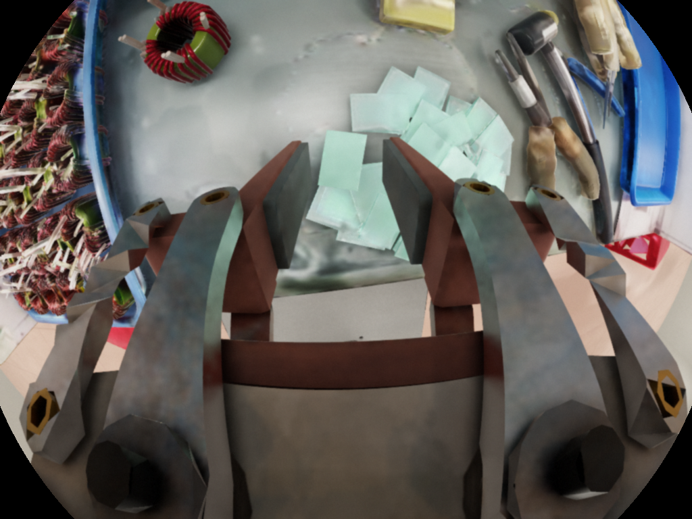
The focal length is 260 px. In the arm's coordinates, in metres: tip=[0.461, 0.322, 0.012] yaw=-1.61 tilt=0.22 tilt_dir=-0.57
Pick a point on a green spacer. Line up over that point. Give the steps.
Green spacer: pixel (342, 171)
Going straight down, the gripper lands at: (337, 155)
Error right in the image ≈ 0.002 m
Error up in the image ≈ -0.009 m
Image right, in the arm's axes = (cos(yaw), sin(yaw)) = (cos(-1.61), sin(-1.61)) = (-0.039, -0.999)
Image up, in the arm's axes = (-sin(yaw), cos(yaw)) = (0.999, -0.039)
Move = error right · image right + error up · image up = 0.002 · (-0.039, -0.999) + (-0.009) · (0.999, -0.039) = (-0.009, -0.002) m
Goal = tip + move = (0.461, 0.322) + (-0.009, -0.002) = (0.452, 0.320) m
Distance to move = √((-0.009)² + (-0.002)²) = 0.009 m
Lined up already (within 0.02 m)? 0.009 < 0.02, so yes
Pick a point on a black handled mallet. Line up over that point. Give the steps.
Black handled mallet: pixel (525, 35)
Going straight down, the gripper lands at: (337, 155)
Error right in the image ≈ 0.127 m
Error up in the image ≈ 0.095 m
Image right, in the arm's axes = (cos(yaw), sin(yaw)) = (cos(-1.61), sin(-1.61)) = (-0.039, -0.999)
Image up, in the arm's axes = (-sin(yaw), cos(yaw)) = (0.999, -0.039)
Move = error right · image right + error up · image up = 0.127 · (-0.039, -0.999) + 0.095 · (0.999, -0.039) = (0.090, -0.131) m
Goal = tip + move = (0.461, 0.322) + (0.090, -0.131) = (0.551, 0.191) m
Distance to move = √(0.090² + (-0.131)²) = 0.159 m
Lined up already (within 0.02 m)? 0.159 ≥ 0.02, so no
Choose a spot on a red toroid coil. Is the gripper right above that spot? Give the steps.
Red toroid coil: pixel (179, 30)
Going straight down, the gripper lands at: (337, 155)
Error right in the image ≈ -0.086 m
Error up in the image ≈ 0.090 m
Image right, in the arm's axes = (cos(yaw), sin(yaw)) = (cos(-1.61), sin(-1.61)) = (-0.039, -0.999)
Image up, in the arm's axes = (-sin(yaw), cos(yaw)) = (0.999, -0.039)
Move = error right · image right + error up · image up = -0.086 · (-0.039, -0.999) + 0.090 · (0.999, -0.039) = (0.093, 0.082) m
Goal = tip + move = (0.461, 0.322) + (0.093, 0.082) = (0.554, 0.404) m
Distance to move = √(0.093² + 0.082²) = 0.124 m
Lined up (within 0.02 m)? 0.124 ≥ 0.02, so no
